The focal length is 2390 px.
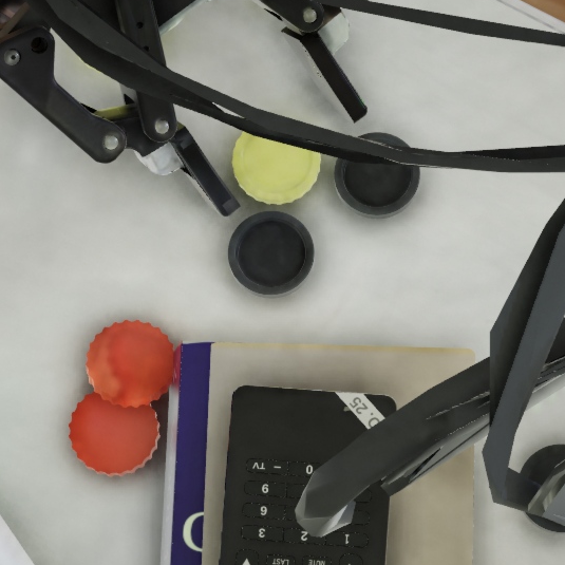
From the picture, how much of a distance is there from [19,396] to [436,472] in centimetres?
15.7

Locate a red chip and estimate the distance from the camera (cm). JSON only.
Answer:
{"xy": [117, 360], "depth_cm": 86.1}

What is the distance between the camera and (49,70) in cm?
82.5

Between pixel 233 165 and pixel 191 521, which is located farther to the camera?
pixel 233 165

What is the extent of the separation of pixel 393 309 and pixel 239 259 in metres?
0.059

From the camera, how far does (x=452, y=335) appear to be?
0.870 m

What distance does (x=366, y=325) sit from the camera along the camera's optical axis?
87.2 cm

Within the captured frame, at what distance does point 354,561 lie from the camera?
2.619 ft

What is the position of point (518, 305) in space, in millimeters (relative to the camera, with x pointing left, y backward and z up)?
(-48, -486, -5)

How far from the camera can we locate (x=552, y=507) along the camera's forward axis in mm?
525

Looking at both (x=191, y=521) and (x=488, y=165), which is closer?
(x=488, y=165)

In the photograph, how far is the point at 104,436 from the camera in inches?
33.84

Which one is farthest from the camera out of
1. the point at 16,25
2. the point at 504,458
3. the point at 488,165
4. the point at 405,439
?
the point at 16,25

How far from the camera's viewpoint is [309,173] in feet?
2.887

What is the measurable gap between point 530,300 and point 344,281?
39.1 cm

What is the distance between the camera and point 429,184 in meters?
0.883

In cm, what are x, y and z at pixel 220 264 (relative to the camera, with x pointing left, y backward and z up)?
(2.3, -88.0, 0.7)

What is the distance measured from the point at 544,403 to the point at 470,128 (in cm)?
10.7
